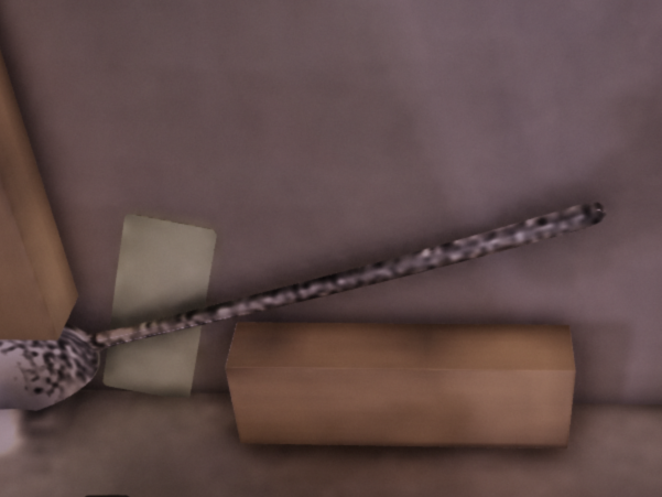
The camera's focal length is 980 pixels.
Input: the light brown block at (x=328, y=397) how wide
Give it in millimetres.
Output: It's about 29 millimetres across.
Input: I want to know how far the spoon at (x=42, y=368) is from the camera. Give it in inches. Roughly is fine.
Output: Close to 9 inches.
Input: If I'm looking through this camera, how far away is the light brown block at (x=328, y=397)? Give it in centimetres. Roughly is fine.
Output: 22 centimetres from the camera.
